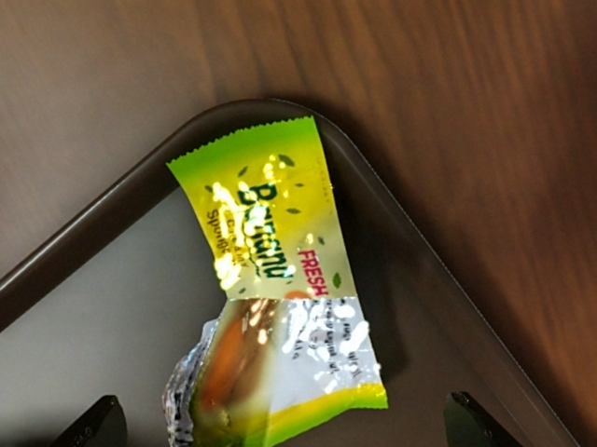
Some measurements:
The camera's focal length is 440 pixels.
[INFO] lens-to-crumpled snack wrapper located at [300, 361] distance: 185 mm
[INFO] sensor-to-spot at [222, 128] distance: 165 mm
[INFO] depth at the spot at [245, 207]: 168 mm
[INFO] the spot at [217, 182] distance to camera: 167 mm
